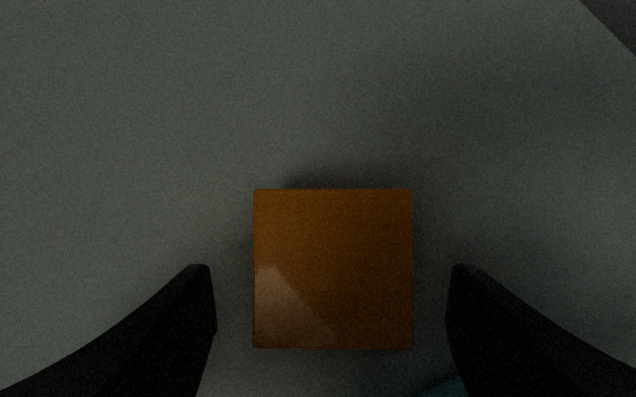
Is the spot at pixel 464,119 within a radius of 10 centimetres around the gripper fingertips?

Yep.

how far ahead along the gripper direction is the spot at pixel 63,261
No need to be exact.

3 centimetres.

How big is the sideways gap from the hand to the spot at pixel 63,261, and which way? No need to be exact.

Left: 9 centimetres.

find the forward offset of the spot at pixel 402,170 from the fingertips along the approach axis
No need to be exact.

4 centimetres.

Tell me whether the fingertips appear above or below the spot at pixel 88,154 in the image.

Below.

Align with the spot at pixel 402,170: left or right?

Right.

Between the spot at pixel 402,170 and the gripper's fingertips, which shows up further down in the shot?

The gripper's fingertips.

